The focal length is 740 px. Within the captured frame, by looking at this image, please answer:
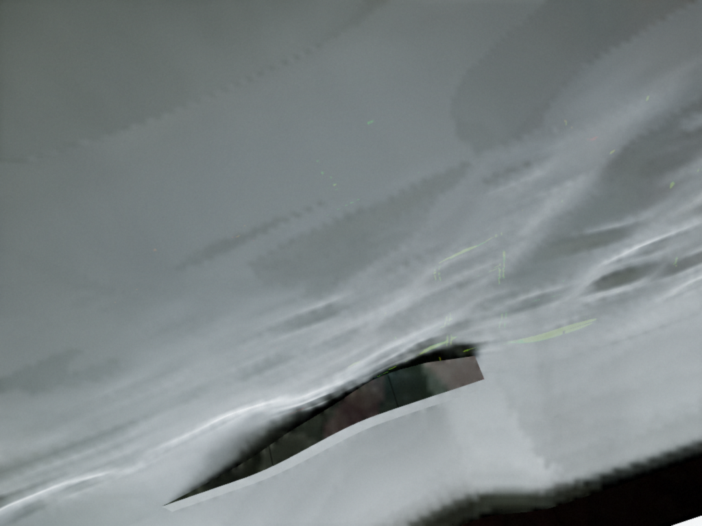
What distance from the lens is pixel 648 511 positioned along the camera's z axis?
5.315ft

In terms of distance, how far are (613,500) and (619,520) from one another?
0.044 meters

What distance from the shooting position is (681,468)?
1654 mm

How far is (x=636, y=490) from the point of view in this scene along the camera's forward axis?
1650 mm

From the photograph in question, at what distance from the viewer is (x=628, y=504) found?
163.8cm

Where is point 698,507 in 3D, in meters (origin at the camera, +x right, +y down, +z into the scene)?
(0.750, 0.528, 1.602)

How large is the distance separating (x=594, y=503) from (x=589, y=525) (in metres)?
0.051

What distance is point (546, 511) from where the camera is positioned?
1.671 meters

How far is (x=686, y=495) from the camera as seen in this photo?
162.0cm

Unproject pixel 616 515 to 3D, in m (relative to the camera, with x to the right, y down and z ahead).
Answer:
(0.584, 0.555, 1.632)

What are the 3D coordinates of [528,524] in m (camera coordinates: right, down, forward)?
(0.397, 0.588, 1.664)

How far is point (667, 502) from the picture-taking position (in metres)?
1.622

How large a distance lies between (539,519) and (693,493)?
336 mm

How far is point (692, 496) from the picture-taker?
5.304 feet

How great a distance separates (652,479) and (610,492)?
97 mm

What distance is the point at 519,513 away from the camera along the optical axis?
66.21 inches

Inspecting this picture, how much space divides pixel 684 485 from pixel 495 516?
419mm

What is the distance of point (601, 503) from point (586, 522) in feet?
0.182
